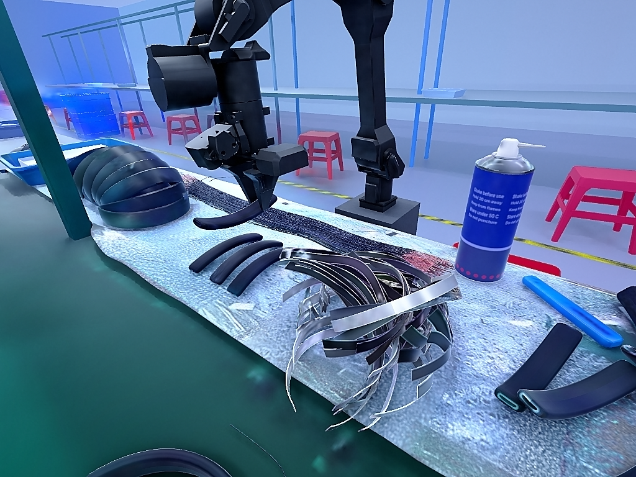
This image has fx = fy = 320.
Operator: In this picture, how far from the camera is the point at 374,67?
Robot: 21.5 inches
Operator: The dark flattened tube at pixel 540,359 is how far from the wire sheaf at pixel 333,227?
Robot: 14.5 inches
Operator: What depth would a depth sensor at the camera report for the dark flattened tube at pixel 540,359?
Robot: 12.8 inches
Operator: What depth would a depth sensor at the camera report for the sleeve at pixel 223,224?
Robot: 17.5 inches
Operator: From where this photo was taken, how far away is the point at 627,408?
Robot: 11.3 inches
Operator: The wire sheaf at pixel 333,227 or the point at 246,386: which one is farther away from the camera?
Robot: The wire sheaf at pixel 333,227
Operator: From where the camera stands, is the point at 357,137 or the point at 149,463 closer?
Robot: The point at 149,463
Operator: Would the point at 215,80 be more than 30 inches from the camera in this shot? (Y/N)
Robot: N
